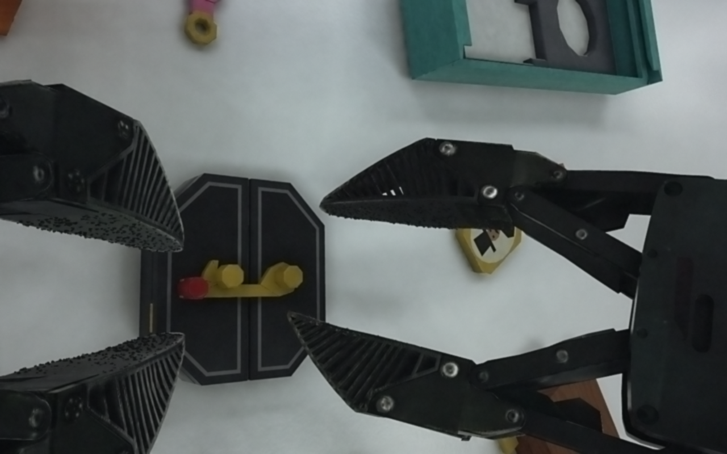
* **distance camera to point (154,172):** 17 centimeters
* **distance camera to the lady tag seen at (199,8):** 27 centimeters
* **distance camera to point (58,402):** 12 centimeters
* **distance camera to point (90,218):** 15 centimeters
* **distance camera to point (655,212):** 19 centimeters
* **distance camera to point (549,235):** 22 centimeters
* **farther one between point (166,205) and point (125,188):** Point (166,205)
